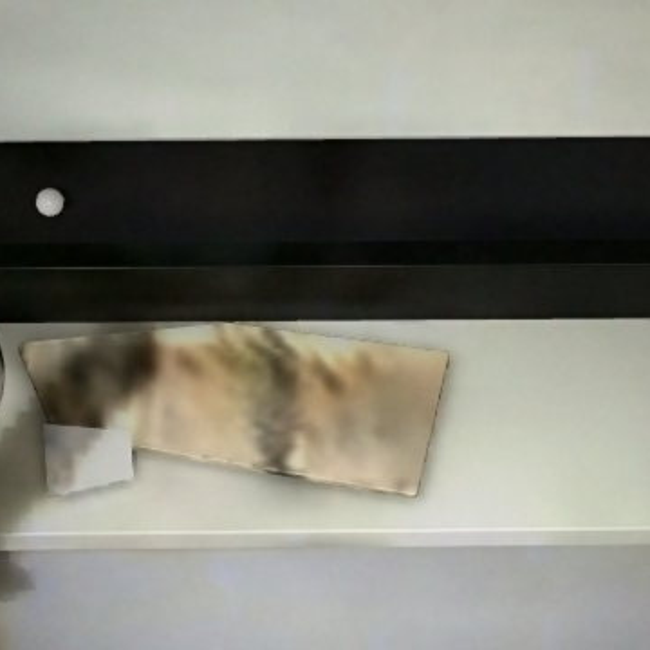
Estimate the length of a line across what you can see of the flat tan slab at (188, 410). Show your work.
Real size ≈ 24.6 cm
Endpoints: (43, 410), (436, 410)
Apparent size = 436 - 43 = 393 px
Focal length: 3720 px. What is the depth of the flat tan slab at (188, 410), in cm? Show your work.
Depth = focal length * real size / apparent size = 3720 * 24.6 / 393 = 232.9 cm
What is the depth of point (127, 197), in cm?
229.6
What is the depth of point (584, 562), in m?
2.35
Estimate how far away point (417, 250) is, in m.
2.34
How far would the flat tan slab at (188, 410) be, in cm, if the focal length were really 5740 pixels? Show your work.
Depth = focal length * real size / apparent size = 5740 * 24.6 / 393 = 359.3 cm
